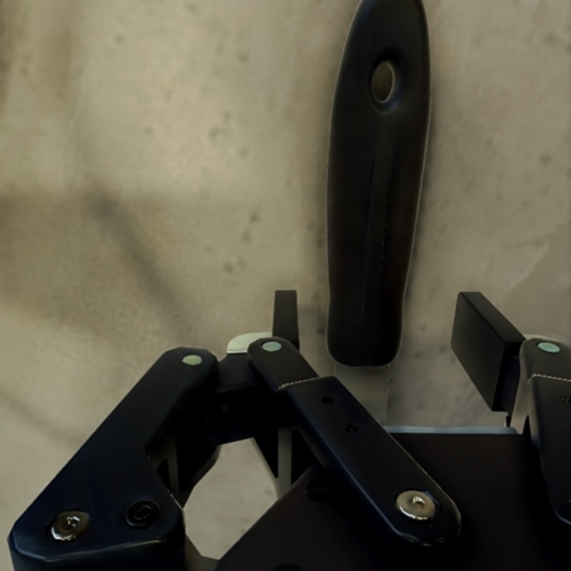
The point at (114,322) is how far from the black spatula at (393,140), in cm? 12.1 centimeters
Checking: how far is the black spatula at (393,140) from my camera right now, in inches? 5.9 inches
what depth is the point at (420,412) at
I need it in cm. 20.8 centimeters
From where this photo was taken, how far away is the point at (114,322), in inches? 7.5 inches
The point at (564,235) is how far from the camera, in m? 0.182 meters
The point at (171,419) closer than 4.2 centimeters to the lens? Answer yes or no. no
